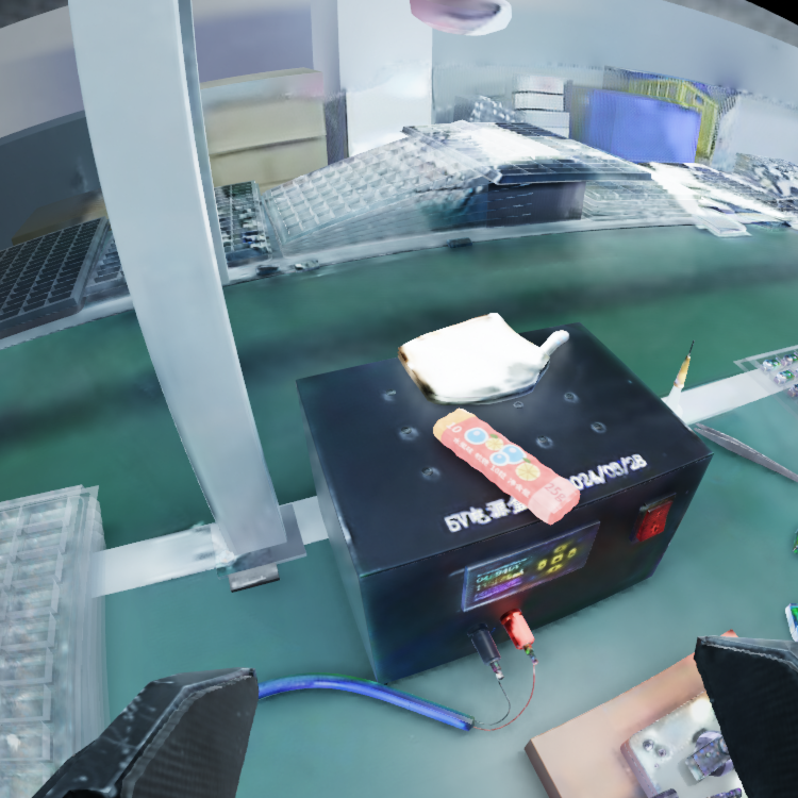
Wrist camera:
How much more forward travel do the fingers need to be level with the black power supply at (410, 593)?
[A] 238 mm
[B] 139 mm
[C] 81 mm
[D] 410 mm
[B] 139 mm
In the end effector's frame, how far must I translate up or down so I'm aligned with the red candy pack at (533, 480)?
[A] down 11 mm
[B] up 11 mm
[B] up 11 mm
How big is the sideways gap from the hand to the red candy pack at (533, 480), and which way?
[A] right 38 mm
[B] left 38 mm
[A] right 38 mm
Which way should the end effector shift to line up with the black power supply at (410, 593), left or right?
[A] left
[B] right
[A] left
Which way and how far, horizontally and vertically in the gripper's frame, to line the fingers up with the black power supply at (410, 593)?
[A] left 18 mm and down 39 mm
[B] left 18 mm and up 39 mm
[A] left 18 mm and down 39 mm
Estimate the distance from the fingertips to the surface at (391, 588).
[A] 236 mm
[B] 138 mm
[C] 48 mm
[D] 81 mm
[B] 138 mm
